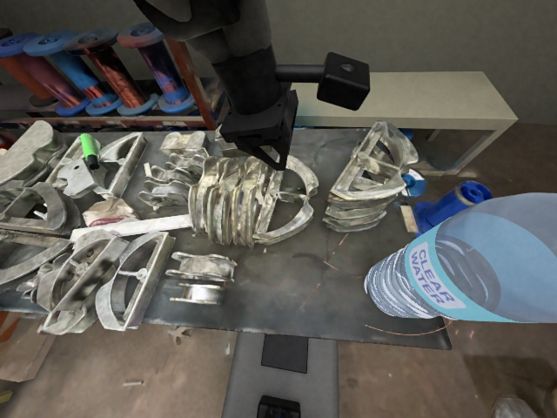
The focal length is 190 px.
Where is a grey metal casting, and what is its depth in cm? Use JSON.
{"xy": [309, 176], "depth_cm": 36.5}
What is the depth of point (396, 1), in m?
1.21
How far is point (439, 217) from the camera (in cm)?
85.9
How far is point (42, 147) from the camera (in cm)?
42.9
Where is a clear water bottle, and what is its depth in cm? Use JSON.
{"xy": [497, 282], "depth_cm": 10.6}
